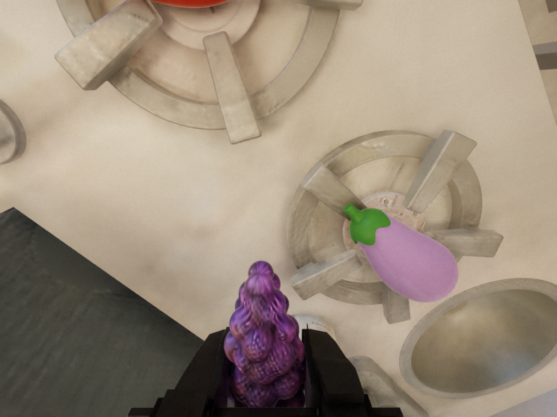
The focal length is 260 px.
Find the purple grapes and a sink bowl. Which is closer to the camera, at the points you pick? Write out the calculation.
Purple grapes: pixel (262, 371), depth ≈ 10.1 cm
Sink bowl: pixel (480, 332), depth ≈ 30.2 cm
Comparison: 10.1 < 30.2
Closer to the camera: purple grapes
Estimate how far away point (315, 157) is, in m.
0.163
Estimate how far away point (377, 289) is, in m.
0.200
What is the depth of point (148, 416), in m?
0.094
